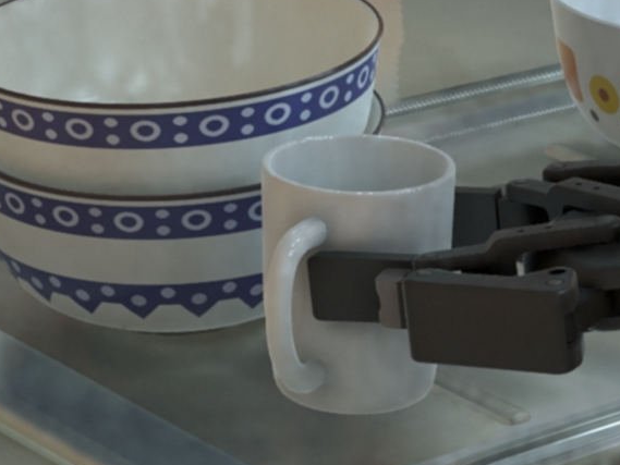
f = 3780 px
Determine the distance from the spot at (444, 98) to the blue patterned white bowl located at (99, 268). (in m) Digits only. 0.33
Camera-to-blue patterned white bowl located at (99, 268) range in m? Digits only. 1.31
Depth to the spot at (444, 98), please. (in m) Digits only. 1.61
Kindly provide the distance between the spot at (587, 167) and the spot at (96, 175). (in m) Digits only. 0.17
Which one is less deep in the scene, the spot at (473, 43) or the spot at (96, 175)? spot at (96, 175)
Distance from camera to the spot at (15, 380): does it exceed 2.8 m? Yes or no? no
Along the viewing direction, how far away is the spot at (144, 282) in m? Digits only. 1.31
